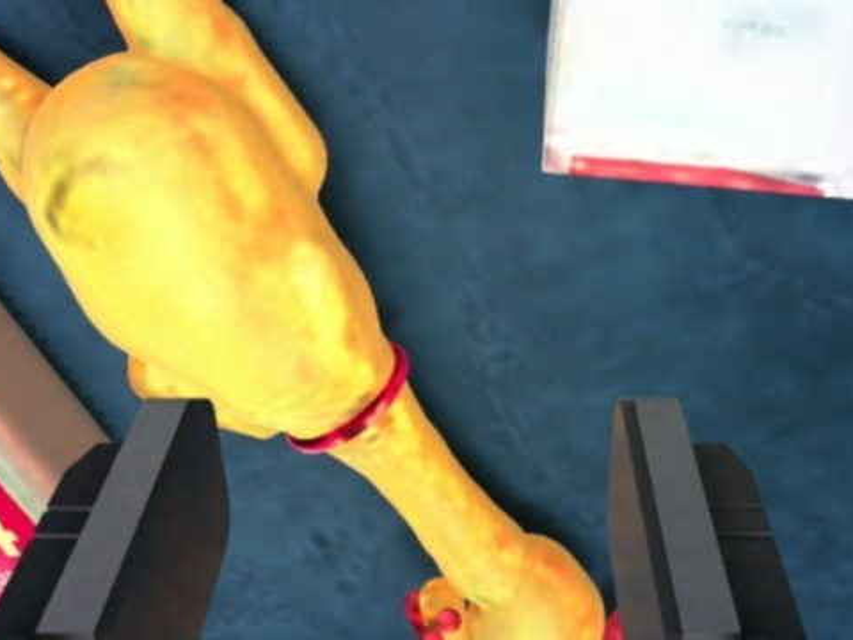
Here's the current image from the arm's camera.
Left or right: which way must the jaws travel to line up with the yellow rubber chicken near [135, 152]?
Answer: left
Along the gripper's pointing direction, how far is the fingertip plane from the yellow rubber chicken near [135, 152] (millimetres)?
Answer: 132
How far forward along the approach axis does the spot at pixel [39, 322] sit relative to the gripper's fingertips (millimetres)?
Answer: 187
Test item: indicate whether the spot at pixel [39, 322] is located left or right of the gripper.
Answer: left
